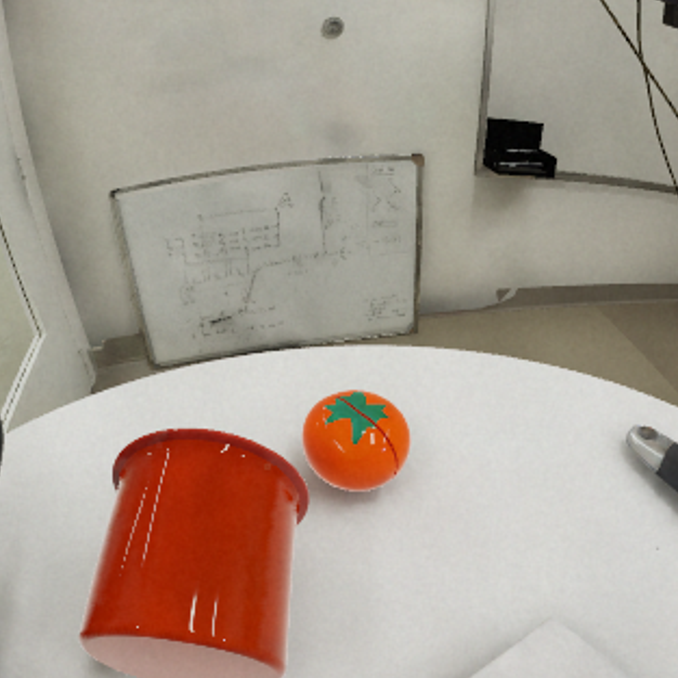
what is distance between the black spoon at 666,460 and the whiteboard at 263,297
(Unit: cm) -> 135.4 cm
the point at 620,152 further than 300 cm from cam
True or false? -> false
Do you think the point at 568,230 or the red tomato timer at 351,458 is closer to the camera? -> the red tomato timer at 351,458
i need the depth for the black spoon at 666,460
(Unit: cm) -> 24.9 cm
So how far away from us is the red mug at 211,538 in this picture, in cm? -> 15.1 cm
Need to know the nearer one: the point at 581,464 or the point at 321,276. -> the point at 581,464
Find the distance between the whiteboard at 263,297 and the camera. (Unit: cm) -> 151.6 cm
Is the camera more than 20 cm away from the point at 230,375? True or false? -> true
